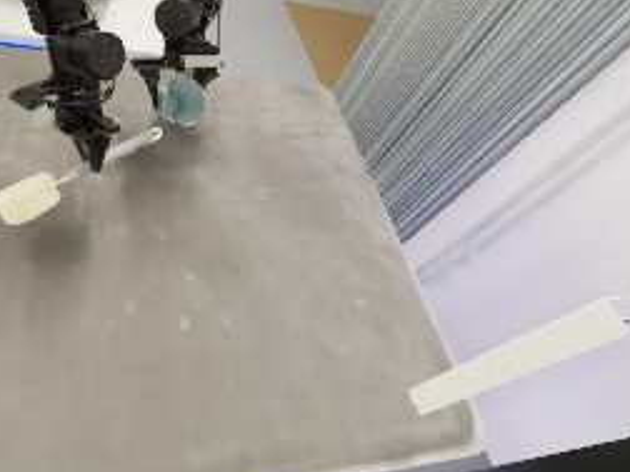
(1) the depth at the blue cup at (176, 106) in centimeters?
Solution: 80.2cm
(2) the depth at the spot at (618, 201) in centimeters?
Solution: 126.9cm
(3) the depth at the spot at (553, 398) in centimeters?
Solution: 147.5cm
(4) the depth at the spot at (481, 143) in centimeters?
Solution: 154.9cm
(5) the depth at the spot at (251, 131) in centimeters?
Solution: 89.3cm
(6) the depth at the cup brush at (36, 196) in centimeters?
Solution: 53.2cm
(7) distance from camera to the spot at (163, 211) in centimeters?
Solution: 70.6cm
